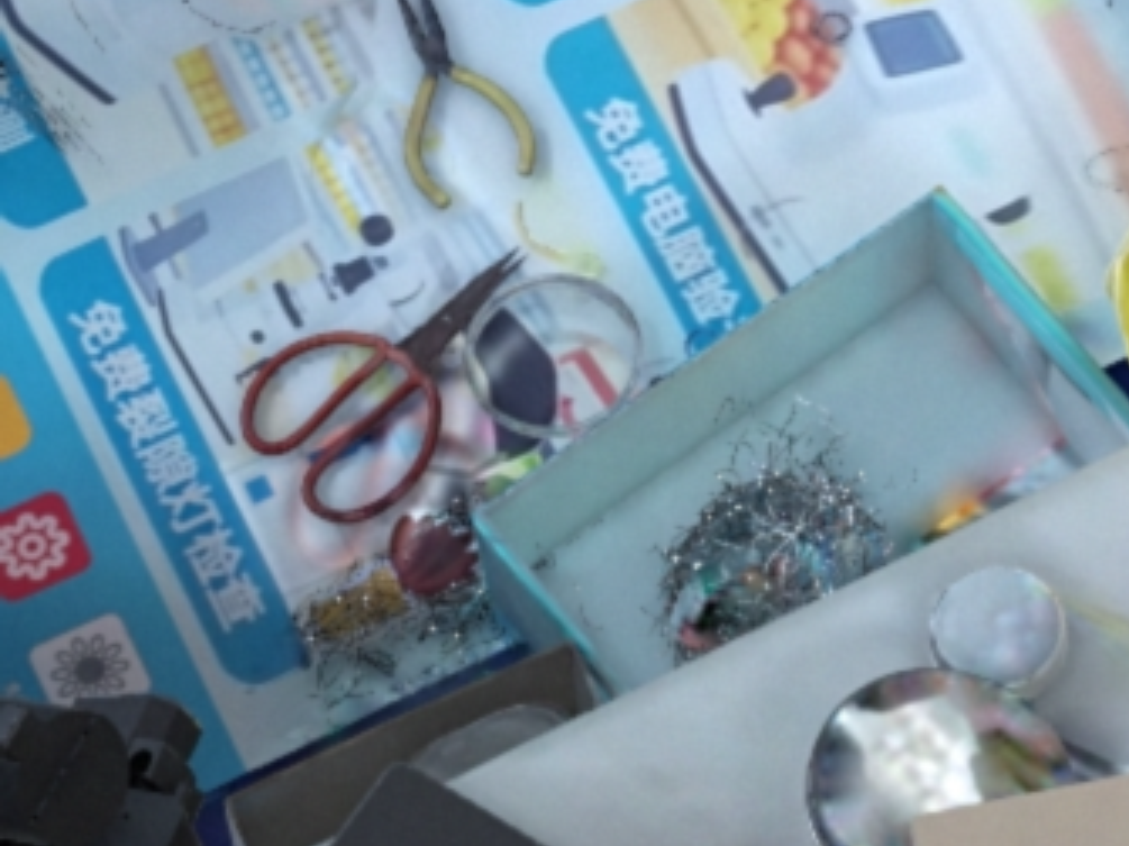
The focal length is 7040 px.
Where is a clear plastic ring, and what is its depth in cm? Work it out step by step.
Pixel: (524, 379)
Endpoints: (462, 355), (643, 355)
Apparent size = 643 − 462 = 181 px
Actual size ≈ 8.8 cm
Distance = focal length × actual size ÷ apparent size = 7040 × 8.8 ÷ 181 = 342.3 cm
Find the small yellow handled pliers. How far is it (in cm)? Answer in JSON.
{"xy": [433, 62], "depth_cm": 350.4}
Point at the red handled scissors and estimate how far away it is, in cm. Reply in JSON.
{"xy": [486, 281], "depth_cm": 344.8}
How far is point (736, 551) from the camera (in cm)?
327.6
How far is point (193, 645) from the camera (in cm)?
336.0
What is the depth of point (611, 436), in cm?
332.2
